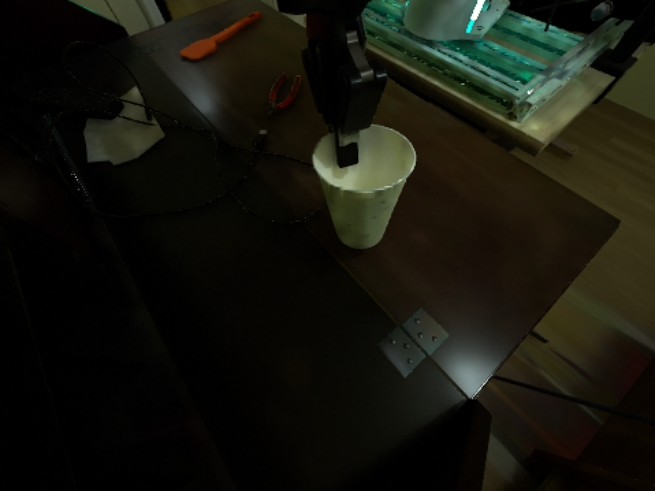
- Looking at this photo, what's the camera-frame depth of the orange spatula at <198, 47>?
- 0.596 m from the camera.
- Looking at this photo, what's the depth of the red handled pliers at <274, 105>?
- 0.500 m from the camera.
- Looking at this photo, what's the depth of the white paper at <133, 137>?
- 0.477 m from the camera.
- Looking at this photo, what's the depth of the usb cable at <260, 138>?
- 0.457 m from the camera.
